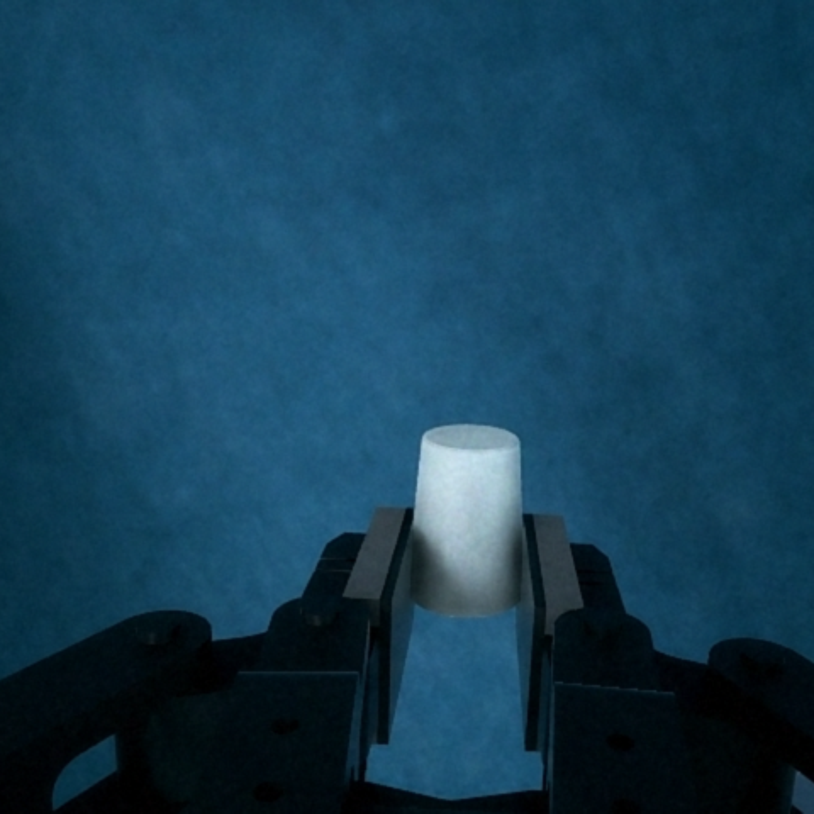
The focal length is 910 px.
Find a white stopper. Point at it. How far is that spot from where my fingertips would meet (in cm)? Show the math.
Where the fingertips would meet: pixel (466, 580), depth ≈ 15.2 cm
White stopper: pixel (457, 504), depth ≈ 14.0 cm
Forward = object depth - fingertip depth = 14.0 - 15.2 = -1.2 cm
Right of the fingertips ≈ -0.1 cm
Down from the fingertips ≈ -1.4 cm
Distance = sqrt(forward^2 + right^2 + down^2) = sqrt((-1.2)^2 + (-0.1)^2 + (-1.4)^2) = 1.8 cm
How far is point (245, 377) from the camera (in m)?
0.260
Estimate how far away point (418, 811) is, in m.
0.081
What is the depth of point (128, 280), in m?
0.257
